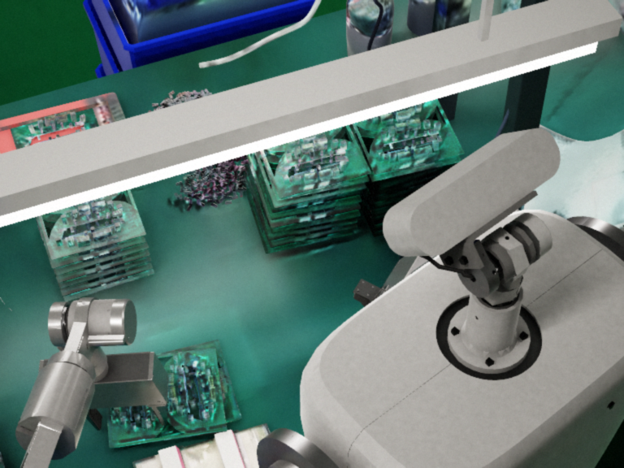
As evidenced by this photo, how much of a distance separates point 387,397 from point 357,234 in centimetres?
113.4

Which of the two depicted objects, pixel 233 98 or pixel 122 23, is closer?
pixel 233 98

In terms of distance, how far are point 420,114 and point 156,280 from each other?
519 mm

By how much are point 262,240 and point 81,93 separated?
505 millimetres

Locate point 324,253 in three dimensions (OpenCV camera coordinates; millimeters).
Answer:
(21, 32, 2165)

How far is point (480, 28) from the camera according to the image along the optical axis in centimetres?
121.0

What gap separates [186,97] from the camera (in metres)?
2.387

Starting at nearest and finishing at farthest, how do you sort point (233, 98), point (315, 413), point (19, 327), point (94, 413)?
point (315, 413) < point (233, 98) < point (94, 413) < point (19, 327)

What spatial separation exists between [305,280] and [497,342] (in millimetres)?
1064

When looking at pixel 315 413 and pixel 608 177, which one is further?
pixel 608 177

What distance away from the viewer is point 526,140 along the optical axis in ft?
3.309

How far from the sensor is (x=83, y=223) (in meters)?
2.057

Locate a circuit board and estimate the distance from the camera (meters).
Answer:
(123,433), 1.918 meters

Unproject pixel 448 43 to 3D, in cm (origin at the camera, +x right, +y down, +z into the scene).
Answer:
(13.0, -18.1, 121.7)

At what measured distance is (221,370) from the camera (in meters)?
1.992

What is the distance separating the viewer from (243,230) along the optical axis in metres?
2.197

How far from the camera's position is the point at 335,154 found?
2061mm

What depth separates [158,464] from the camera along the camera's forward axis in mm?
1904
